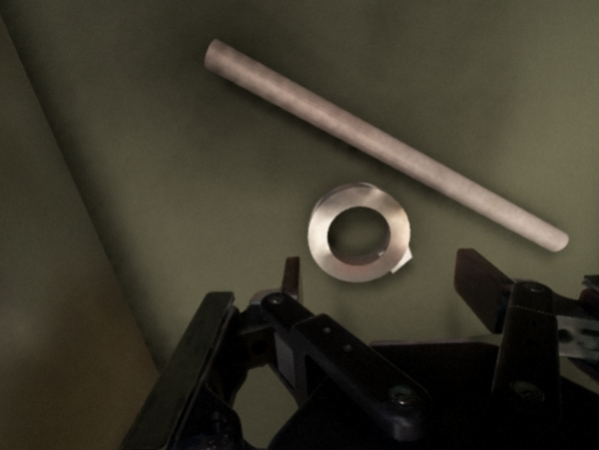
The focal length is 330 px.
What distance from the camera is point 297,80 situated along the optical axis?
20.6cm

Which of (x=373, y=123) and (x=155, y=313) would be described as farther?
(x=155, y=313)

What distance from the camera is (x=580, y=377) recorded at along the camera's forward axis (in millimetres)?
207

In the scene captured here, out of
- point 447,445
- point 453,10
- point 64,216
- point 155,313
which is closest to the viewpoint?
point 447,445

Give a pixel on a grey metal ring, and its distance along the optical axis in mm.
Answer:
(391, 258), 220 mm

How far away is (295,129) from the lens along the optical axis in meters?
0.22

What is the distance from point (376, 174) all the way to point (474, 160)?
0.208 feet

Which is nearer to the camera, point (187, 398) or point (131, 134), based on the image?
point (187, 398)

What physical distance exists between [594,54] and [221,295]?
0.812 feet

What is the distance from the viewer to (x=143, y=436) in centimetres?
6.4

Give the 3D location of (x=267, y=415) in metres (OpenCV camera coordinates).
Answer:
(-0.022, 0.132, 0.230)

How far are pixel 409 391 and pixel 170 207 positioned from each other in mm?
207

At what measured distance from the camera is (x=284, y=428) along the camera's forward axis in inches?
2.79

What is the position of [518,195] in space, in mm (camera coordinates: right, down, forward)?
(147, -19, 224)

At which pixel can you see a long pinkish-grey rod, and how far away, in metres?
[399, 151], 0.199 metres

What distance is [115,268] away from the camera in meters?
0.25

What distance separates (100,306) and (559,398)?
255 millimetres

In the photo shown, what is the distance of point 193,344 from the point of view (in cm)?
9.0

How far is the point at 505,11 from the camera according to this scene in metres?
0.19
